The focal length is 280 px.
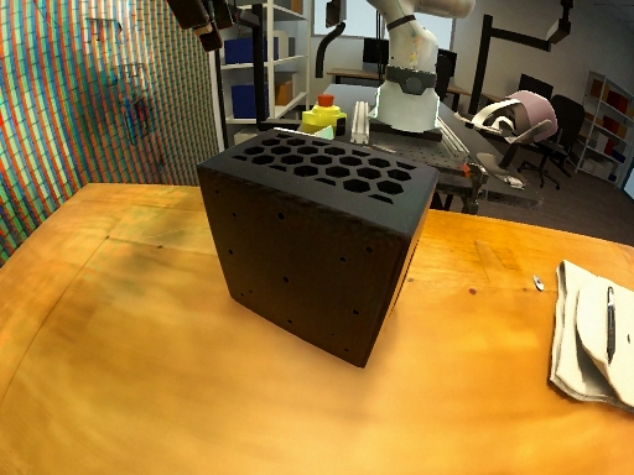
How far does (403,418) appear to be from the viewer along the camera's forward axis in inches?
6.38

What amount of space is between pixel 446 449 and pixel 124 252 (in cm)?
38.2

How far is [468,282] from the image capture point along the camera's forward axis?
0.863 ft

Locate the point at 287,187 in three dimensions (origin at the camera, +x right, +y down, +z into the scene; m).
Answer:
(-0.014, -0.025, 0.135)

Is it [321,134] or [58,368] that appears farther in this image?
[321,134]

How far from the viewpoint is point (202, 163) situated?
0.158 m

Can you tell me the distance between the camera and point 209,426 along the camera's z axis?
6.03 inches

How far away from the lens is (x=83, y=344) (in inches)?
7.25

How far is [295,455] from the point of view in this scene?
0.142m

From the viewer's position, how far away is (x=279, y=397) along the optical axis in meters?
0.176

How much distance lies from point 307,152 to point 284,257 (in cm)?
7.4

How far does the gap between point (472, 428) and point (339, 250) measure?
0.173 meters

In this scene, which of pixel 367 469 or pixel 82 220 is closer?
pixel 367 469

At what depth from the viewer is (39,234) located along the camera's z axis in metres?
0.304

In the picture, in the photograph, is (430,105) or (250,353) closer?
(250,353)

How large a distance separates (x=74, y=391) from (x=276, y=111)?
2.178 metres

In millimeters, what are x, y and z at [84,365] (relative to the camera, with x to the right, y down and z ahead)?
(-210, 116, 169)
